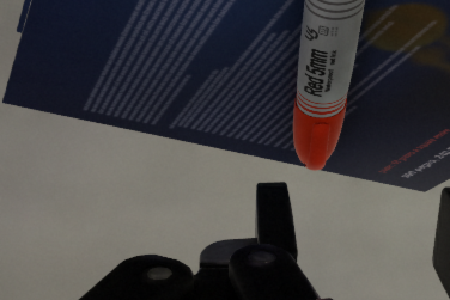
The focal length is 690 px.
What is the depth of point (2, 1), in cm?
72.9
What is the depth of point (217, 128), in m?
0.336
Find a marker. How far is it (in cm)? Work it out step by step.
Pixel: (329, 53)
Edge pixels: (300, 41), (356, 47)
Apparent span = sqrt((356 - 300)^2 + (47 - 41)^2) = 56 px
Physical span: about 2.0 cm
Depth = focal length * physical span / apparent span = 690 * 2.0 / 56 = 24.6 cm
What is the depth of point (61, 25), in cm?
26.2
